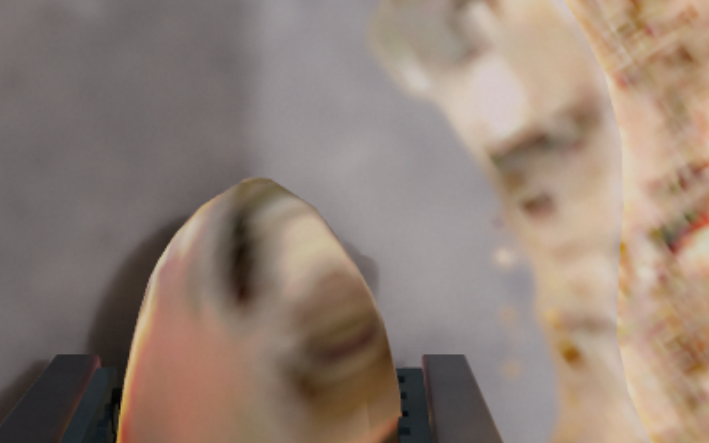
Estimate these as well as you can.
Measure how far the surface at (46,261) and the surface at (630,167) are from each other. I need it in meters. Approx. 0.069 meters
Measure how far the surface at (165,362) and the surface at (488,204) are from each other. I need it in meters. Approx. 0.048 meters
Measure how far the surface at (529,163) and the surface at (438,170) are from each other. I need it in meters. Approx. 0.010 meters
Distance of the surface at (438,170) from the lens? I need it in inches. Approx. 6.2 inches
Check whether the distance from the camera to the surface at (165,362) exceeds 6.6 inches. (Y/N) N
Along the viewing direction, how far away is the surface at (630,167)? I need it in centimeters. Approx. 15.7 centimeters
